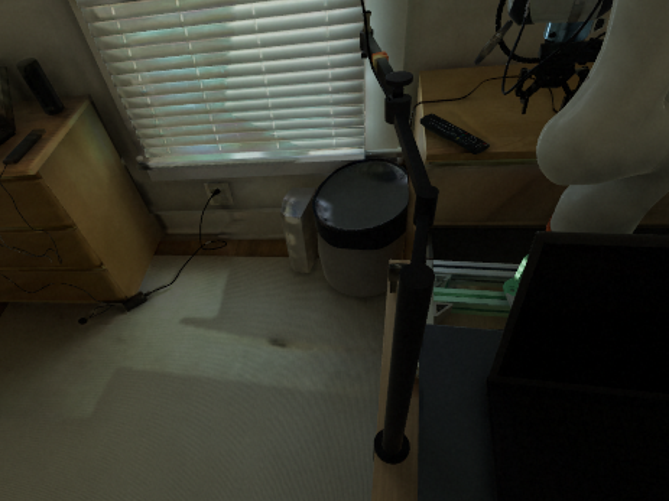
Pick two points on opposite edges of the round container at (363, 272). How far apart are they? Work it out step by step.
Physical size ≈ 33.1 cm
Edge pixels: (319, 257), (402, 252)
Size in the image = √((402 − 319)² + (257 − 252)²) = 83 px
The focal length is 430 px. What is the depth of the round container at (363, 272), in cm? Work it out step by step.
Depth = focal length × physical size / size in the image = 430 × 33.1 / 83 = 171.5 cm
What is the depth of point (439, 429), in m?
0.572
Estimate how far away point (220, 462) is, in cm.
148.3
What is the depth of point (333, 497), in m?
1.363
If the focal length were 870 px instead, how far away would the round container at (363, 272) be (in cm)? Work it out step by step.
Depth = focal length × physical size / size in the image = 870 × 33.1 / 83 = 347.0 cm
